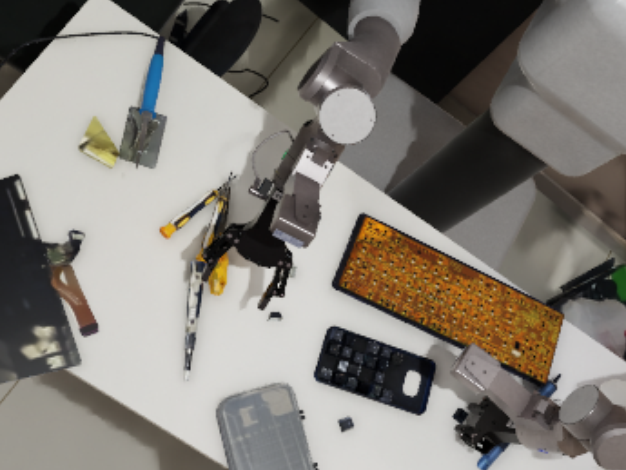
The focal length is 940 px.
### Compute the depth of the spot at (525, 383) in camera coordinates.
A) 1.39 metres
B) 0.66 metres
A

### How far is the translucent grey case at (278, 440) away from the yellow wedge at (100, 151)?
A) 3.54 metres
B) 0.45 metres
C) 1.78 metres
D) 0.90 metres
B

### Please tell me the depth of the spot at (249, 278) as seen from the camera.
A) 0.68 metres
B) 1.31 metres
B

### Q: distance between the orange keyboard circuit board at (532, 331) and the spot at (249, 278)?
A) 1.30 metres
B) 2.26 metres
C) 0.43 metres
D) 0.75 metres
C

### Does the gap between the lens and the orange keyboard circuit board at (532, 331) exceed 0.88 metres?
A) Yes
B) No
A

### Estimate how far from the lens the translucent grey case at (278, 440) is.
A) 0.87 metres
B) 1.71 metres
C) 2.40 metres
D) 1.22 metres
D

